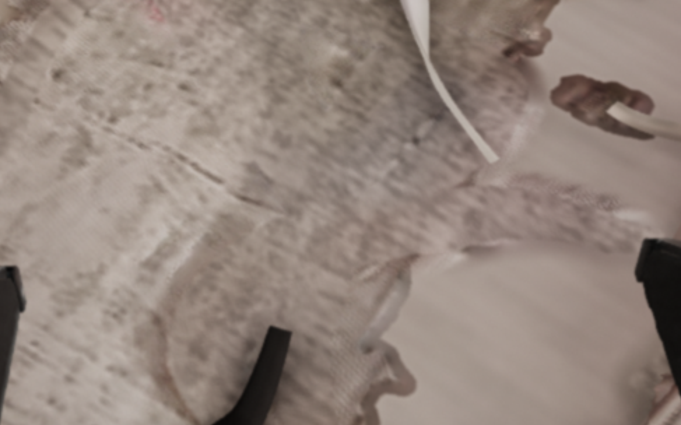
Input: Please report how much more distance separates the camera from pixel [251, 413] than from pixel [13, 273]. A rough figure will do.
Output: 15 centimetres
Input: From where this photo was taken, how far away is pixel [274, 379]? A rough figure will do.
Output: 25 centimetres
Input: Give me the range from the camera to pixel [257, 415]. A rough figure will do.
Output: 25 centimetres
Input: Which one is more in the foreground, pixel [659, 424] or pixel [648, 248]?
Output: Pixel [648, 248]
